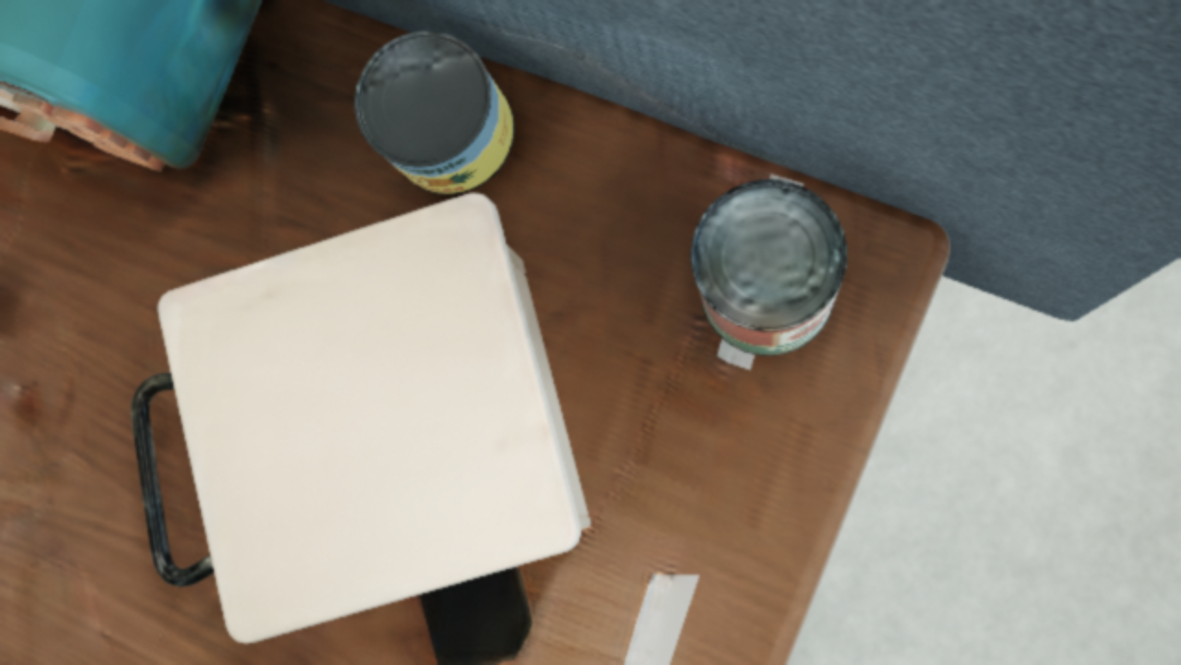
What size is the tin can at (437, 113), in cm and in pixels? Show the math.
Real size: about 8.1 cm
Endpoints: (376, 52), (497, 173)
Size in pixels = sqrt((497 - 376)^2 + (173 - 52)^2) = 171 px
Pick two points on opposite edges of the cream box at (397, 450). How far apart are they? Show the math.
Real size: about 15.2 cm
Endpoints: (199, 503), (560, 408)
Size in pixels = sqrt((560 - 199)^2 + (503 - 408)^2) = 373 px
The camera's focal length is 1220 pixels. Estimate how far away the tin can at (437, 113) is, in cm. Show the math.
Distance from the camera = focal length * real size / size in pixels = 1220 * 8.1 / 171 = 57.8 cm
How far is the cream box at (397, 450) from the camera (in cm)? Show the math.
Distance from the camera = focal length * real size / size in pixels = 1220 * 15.2 / 373 = 49.7 cm
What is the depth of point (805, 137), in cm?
52.8
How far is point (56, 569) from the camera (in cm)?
60.6
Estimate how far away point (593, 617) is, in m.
0.563
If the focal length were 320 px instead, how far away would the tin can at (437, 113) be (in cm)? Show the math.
Distance from the camera = focal length * real size / size in pixels = 320 * 8.1 / 171 = 15.2 cm
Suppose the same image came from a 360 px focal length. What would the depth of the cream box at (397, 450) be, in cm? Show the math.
Distance from the camera = focal length * real size / size in pixels = 360 * 15.2 / 373 = 14.7 cm
